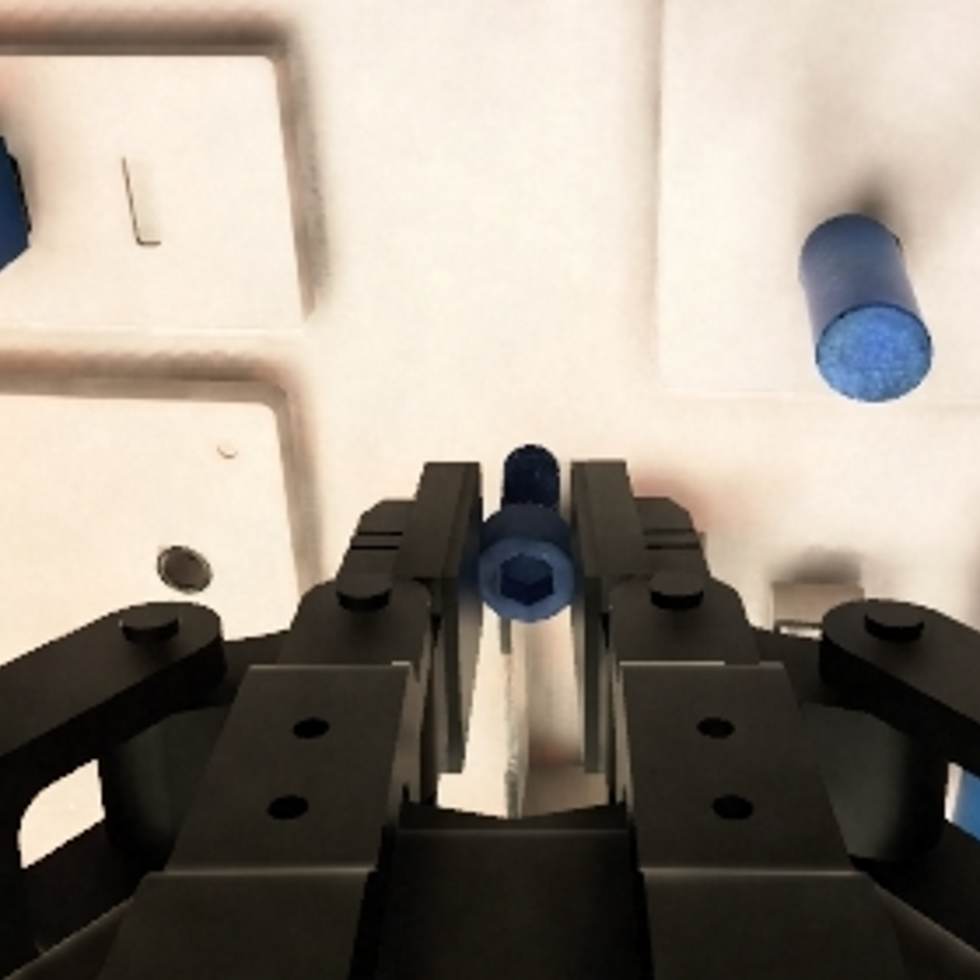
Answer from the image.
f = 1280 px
**What's the minimum gripper opening that fits around the blue cylinder at (x=876, y=306)? (in mm)**
15 millimetres

**Measure how far the small blue bolt at (x=526, y=575) and the blue cylinder at (x=876, y=306) are from each other. (in mm)**
61 millimetres

